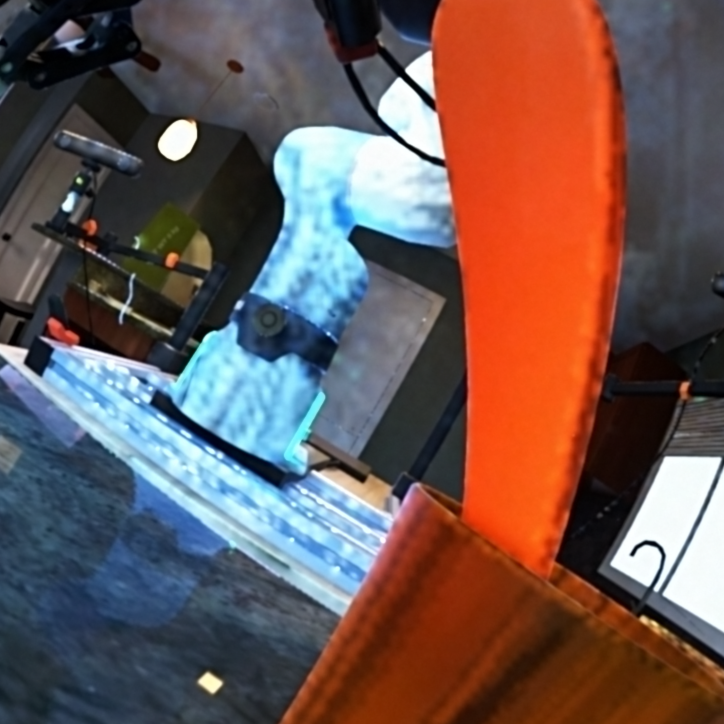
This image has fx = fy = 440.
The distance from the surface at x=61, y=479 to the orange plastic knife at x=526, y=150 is 20.6 cm.
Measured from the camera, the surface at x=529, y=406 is 4.4 cm away.
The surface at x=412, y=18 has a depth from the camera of 21.4 cm.
